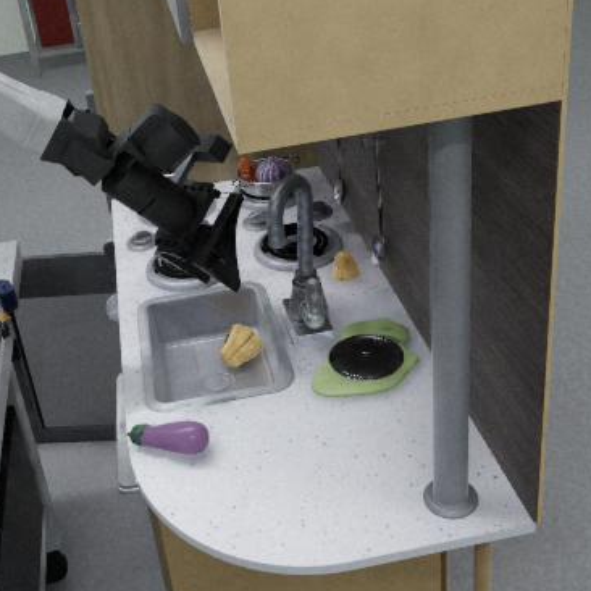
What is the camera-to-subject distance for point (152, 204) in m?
1.054

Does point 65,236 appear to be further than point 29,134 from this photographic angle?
Yes

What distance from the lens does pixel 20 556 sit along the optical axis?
4.028 ft

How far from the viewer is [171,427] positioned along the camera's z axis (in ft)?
3.304

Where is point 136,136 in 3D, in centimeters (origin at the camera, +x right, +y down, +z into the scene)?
(-18.1, -18.1, 101.1)

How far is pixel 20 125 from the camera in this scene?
38.62 inches

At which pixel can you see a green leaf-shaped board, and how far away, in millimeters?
[378,326], 1181 millimeters

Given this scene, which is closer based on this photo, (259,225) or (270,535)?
(270,535)

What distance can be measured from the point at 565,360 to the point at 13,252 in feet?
3.874

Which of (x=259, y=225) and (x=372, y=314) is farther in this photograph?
(x=259, y=225)

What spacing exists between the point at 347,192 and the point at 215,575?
59.6 centimetres

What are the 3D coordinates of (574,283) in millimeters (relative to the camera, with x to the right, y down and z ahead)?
(661, -32, 2225)

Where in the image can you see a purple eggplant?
(167, 435)

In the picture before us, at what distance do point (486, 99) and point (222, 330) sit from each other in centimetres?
73.0

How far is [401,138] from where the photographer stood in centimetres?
108.2

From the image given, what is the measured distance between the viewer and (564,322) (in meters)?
2.099

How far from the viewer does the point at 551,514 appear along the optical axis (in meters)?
1.641

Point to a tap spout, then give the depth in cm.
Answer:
(275, 205), 103.9 cm

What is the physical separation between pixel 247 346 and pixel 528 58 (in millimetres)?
676

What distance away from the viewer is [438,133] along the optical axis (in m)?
0.709
